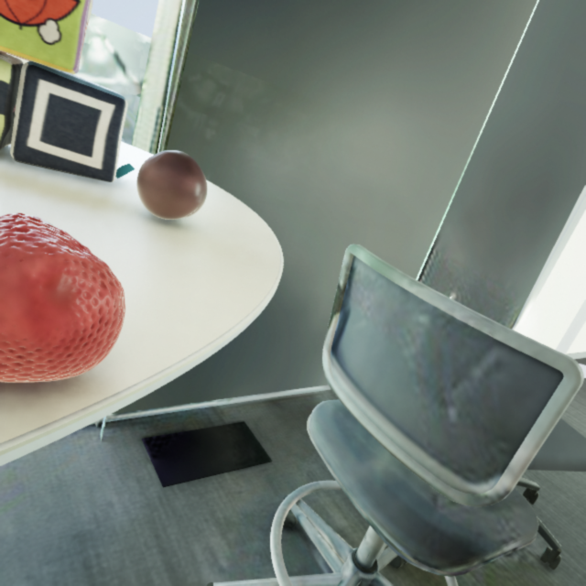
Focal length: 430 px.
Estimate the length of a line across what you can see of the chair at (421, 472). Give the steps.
Physical size ≈ 53.6 cm
Opposite edges: (306, 424), (538, 521)
Apparent size = sqrt((538 - 306)^2 + (521 - 424)^2) = 251 px
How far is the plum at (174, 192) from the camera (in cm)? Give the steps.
Physical size ≈ 5.1 cm
Opposite edges: (155, 154), (186, 216)
Apparent size = sqrt((186 - 155)^2 + (216 - 154)^2) = 69 px
Distance from the camera = focal length * physical size / apparent size = 430 * 5.1 / 69 = 31.8 cm
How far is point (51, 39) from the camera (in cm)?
33.3
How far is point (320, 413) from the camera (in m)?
1.034
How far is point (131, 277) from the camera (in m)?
0.221
